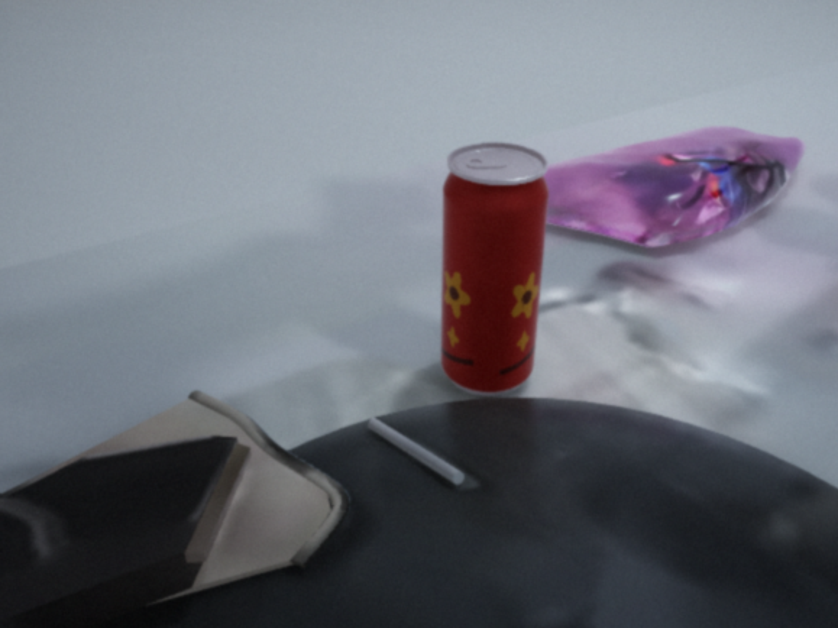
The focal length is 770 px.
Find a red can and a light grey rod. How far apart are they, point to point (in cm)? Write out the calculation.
Red can: at (494, 258), depth ~ 40.8 cm
Light grey rod: at (372, 423), depth ~ 40.2 cm
Difference in the image plane ~ 10.8 cm
Depth difference = 40.8 - 40.2 = 0.6 cm
Total distance = sqrt(difference in the image plane**2 + depth difference**2) = sqrt(10.8**2 + 0.6**2) = 10.8 cm
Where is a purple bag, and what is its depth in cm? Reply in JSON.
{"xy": [743, 174], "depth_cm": 66.9}
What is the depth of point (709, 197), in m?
0.631
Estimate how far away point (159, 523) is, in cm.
30.7
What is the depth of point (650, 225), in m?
0.616
